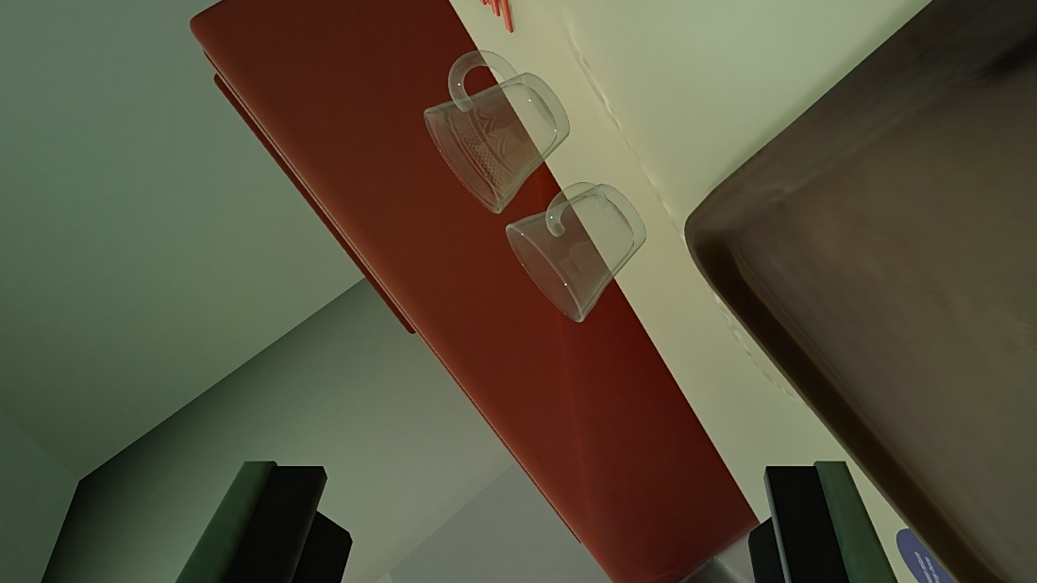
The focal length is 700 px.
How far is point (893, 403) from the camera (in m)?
0.368
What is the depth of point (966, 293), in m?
0.269
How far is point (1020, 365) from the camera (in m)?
0.271
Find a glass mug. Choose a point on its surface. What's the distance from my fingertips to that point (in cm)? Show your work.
Where the fingertips would meet: pixel (550, 459), depth ≈ 11.9 cm
Glass mug: pixel (504, 154), depth ≈ 45.5 cm
Forward = object depth - fingertip depth = 45.5 - 11.9 = 33.6 cm
Right of the fingertips ≈ -5.2 cm
Down from the fingertips ≈ -8.8 cm
Total distance = sqrt(forward^2 + right^2 + down^2) = sqrt(33.6^2 + (-5.2)^2 + (-8.8)^2) = 35.1 cm
